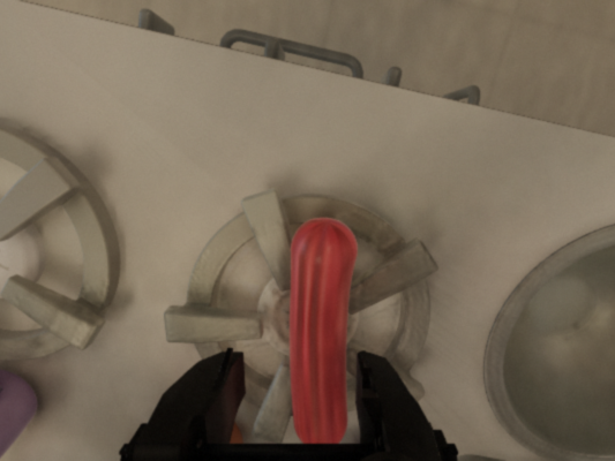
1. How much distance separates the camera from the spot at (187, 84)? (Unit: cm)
17
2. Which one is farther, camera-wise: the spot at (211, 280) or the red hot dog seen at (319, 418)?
spot at (211, 280)
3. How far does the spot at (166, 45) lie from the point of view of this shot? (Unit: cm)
16
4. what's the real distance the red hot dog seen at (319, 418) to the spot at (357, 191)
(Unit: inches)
4
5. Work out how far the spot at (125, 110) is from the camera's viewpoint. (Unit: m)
0.17
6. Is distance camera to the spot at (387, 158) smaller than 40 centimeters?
Yes.
